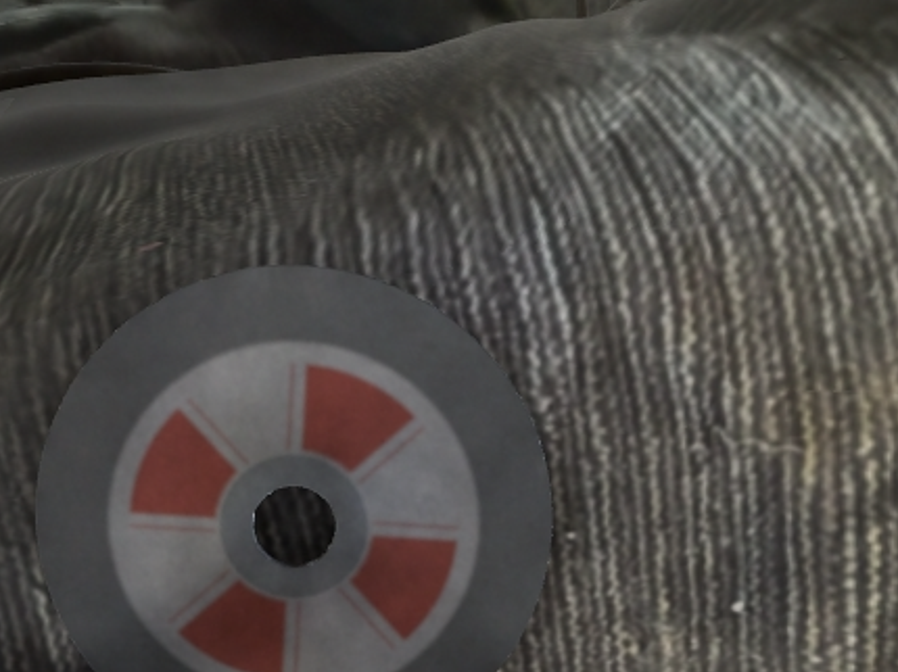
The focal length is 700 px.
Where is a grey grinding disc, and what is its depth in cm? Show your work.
Location: (464, 583)
Opposite edges: (36, 514), (550, 514)
Size in pixels = 550 - 36 = 514 px
Real size ≈ 9.8 cm
Depth = focal length * real size / size in pixels = 700 * 9.8 / 514 = 13.3 cm
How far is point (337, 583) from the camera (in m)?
0.134
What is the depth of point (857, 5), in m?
0.160
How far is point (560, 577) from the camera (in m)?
0.145
